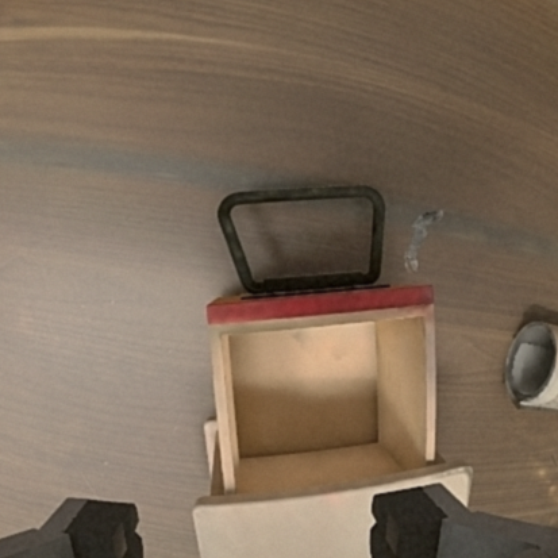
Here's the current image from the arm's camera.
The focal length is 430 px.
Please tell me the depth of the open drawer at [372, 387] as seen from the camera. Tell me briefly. Close to 29.5 cm.
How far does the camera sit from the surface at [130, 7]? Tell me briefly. Maybe 25.9 cm.
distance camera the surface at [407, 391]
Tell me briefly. Close to 23.7 cm.
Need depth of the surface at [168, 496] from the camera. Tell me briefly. 30.1 cm or so.
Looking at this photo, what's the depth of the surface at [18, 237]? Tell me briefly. Somewhere near 26.9 cm.
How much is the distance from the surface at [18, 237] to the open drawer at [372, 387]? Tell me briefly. Best guess: 27.7 cm.
